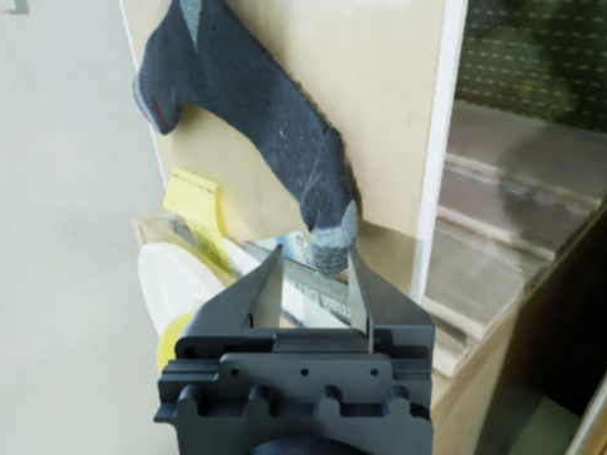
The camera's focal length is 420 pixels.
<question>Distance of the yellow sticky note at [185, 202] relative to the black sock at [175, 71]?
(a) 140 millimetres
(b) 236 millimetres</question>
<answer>(a) 140 millimetres</answer>
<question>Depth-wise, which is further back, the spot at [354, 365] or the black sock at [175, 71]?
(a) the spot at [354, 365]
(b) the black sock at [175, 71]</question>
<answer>(b) the black sock at [175, 71]</answer>
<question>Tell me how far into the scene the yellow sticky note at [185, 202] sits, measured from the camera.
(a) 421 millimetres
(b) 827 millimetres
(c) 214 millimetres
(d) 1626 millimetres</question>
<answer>(a) 421 millimetres</answer>
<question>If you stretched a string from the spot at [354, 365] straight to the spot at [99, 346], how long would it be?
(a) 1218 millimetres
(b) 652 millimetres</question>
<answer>(b) 652 millimetres</answer>
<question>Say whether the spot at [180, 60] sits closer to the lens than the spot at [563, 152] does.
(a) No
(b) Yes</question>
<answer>(b) Yes</answer>
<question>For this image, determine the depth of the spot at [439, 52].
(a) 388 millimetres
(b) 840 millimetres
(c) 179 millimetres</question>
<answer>(c) 179 millimetres</answer>
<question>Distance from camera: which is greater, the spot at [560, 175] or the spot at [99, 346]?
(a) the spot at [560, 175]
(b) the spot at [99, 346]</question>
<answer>(b) the spot at [99, 346]</answer>
